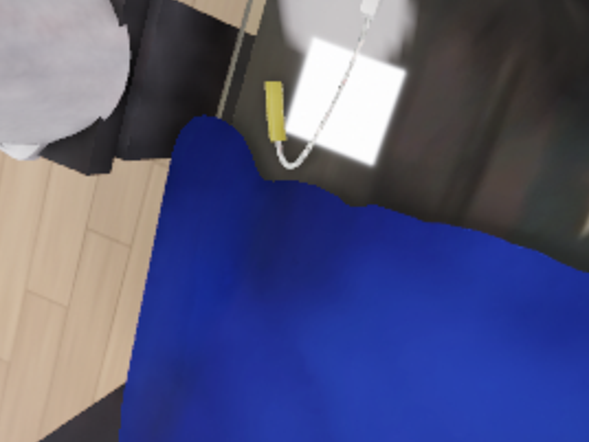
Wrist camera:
nearer item, point x=242, y=315 vs the yellow-tipped white cord at x=273, y=95: The yellow-tipped white cord at x=273, y=95
nearer item, point x=240, y=392 vs point x=491, y=330: Point x=491, y=330
point x=310, y=423 distance to camera: 14.9 inches
sensor-to-point x=289, y=308 distance: 14.4 inches
distance between the yellow-tipped white cord at x=273, y=95 and point x=310, y=423: 10.7 inches
point x=234, y=218 distance from lens: 14.7 inches
point x=310, y=302 depth (from camera): 14.0 inches
